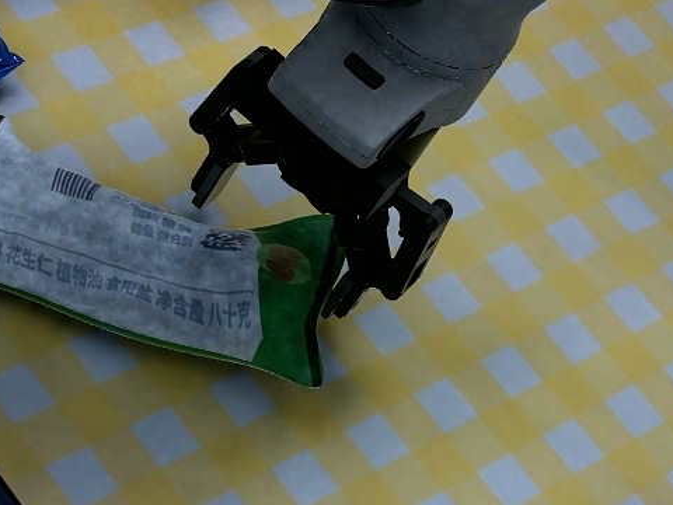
From this vantage point, how far off is the point at (209, 369)?
In camera coordinates, the point at (209, 369) has a depth of 1.32 meters.
How far is the point at (90, 256) to the point at (37, 98)?
Measured in 3D, the distance from the point at (90, 256) to the point at (37, 98) is 0.13 meters.
So how far is the point at (209, 369) from the point at (244, 68)?
The point at (209, 369) and the point at (244, 68) sit about 0.16 meters from each other.
The point at (37, 98): less than 0.6 meters from camera?
no
Estimate, in the real 3D scene, the distance from the point at (279, 156) to the point at (429, 236).
The estimated distance from the point at (429, 236) to the point at (279, 156) is 0.09 meters.
Depth estimate for the point at (429, 236), please.
The point at (429, 236) is at a depth of 1.29 meters.
What distance is the point at (279, 156) from the camera at?
In camera coordinates, the point at (279, 156) has a depth of 1.31 meters.
How far does the camera sit from the point at (244, 68)?
The point at (244, 68) is at a depth of 1.30 meters.
